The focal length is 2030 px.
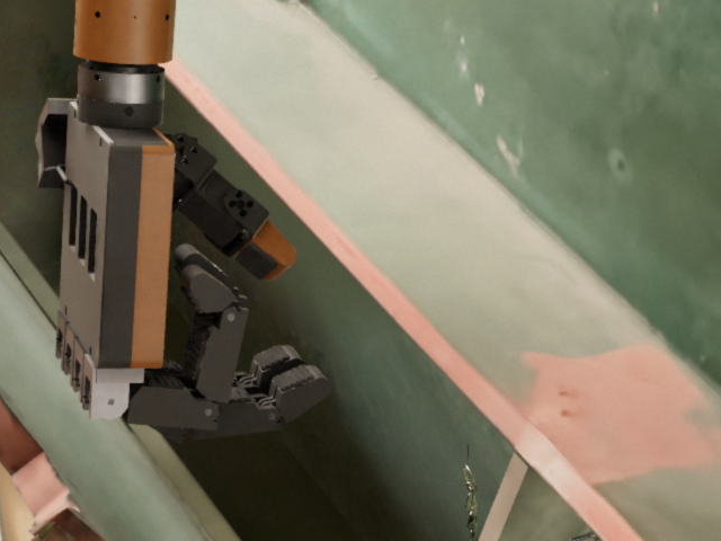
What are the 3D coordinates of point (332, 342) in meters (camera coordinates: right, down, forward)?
(-0.026, 0.066, 1.883)

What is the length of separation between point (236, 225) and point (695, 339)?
0.342 meters

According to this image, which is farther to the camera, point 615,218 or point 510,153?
point 510,153

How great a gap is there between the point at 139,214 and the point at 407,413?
801 mm

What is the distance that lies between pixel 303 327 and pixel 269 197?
0.131m

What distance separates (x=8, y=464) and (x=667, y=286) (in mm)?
445

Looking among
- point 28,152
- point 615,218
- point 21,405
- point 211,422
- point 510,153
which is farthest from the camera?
point 28,152

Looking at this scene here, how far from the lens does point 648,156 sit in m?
1.307

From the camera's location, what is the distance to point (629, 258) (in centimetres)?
137.1

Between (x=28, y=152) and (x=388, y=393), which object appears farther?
(x=28, y=152)

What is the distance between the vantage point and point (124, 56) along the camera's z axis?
1032 mm

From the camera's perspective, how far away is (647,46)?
49.84 inches

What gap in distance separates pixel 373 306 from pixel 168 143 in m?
0.769

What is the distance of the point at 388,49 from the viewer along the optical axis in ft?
5.184

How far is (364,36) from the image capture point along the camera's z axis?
160.9 cm

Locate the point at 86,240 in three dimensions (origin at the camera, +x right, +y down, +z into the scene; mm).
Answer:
(-144, -16, 1064)

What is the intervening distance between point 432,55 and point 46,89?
2.469 feet

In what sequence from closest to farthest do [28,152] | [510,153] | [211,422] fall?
[211,422], [510,153], [28,152]

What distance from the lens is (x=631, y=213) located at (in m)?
1.349

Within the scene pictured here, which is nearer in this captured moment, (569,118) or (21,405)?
(21,405)

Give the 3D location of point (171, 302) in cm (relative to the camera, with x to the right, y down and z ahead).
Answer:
(-21.0, 3.6, 225.9)

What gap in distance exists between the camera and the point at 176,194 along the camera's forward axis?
1.185 meters

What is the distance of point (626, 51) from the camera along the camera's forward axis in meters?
1.288
